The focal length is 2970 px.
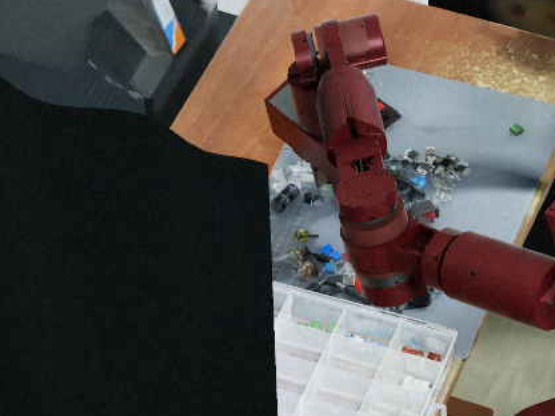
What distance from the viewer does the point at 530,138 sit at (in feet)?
11.976

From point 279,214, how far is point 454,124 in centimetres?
25.9

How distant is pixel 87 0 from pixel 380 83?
0.447 meters

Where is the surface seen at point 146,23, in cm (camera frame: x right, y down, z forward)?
(-17.2, -24.2, 389.1)

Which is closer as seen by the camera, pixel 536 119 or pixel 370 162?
pixel 370 162

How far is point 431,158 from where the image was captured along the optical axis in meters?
3.618

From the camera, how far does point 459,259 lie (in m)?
3.024

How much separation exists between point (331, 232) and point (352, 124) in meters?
0.400

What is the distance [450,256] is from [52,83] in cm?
92.1

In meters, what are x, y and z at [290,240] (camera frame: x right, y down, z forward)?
(0.015, 0.039, 3.549)

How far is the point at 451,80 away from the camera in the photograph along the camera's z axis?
371.8cm

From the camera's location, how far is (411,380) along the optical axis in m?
3.391

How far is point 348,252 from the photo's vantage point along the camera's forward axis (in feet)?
10.237

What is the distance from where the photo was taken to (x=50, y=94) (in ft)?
12.426

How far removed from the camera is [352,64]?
129.62 inches

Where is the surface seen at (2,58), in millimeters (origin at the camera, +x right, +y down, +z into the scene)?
(-355, -193, 3832)

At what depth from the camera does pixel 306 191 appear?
360.1cm

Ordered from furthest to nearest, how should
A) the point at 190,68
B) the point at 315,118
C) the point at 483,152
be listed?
the point at 190,68 → the point at 483,152 → the point at 315,118

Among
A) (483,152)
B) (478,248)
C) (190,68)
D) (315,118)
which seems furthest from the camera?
(190,68)

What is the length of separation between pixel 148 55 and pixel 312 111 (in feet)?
1.695

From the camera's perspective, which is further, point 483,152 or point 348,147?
point 483,152

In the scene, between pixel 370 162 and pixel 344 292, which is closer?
pixel 370 162

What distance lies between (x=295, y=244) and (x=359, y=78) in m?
0.375
